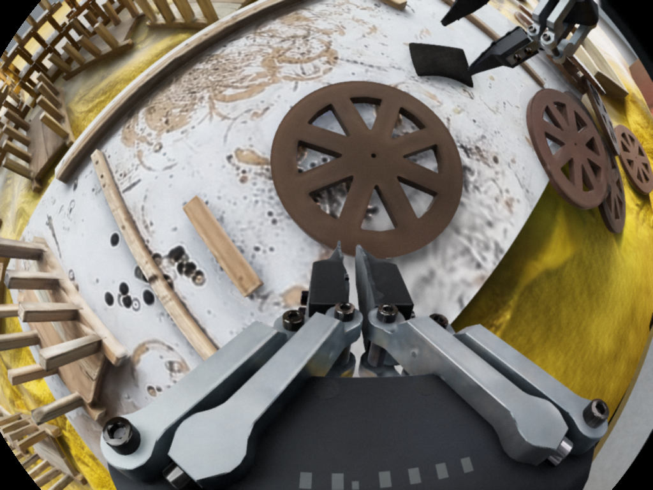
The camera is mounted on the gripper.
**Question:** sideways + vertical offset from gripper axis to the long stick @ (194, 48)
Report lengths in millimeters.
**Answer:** In the wrist camera view, aligning the jaws with the long stick @ (194, 48) takes a move of 132 millimetres left and 153 millimetres up.

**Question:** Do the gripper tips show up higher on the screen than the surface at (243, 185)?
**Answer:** No.

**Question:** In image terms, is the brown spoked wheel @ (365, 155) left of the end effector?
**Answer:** No.

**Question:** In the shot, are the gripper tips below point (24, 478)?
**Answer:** No.

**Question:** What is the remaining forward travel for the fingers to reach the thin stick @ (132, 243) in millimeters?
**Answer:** The along-axis distance from the fingertips to the thin stick @ (132, 243) works out to 6 millimetres.

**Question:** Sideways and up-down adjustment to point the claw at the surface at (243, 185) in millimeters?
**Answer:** To line the gripper up with the surface at (243, 185), it should move 65 millimetres left and 26 millimetres up.

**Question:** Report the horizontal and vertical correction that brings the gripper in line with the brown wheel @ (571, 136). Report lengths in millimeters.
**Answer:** You point straight at the brown wheel @ (571, 136) after moving 237 millimetres right and 91 millimetres up.

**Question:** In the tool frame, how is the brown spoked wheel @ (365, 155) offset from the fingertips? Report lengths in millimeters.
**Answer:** The TCP reaches the brown spoked wheel @ (365, 155) after a tool-frame translation of 13 millimetres right, 44 millimetres up and 41 millimetres forward.

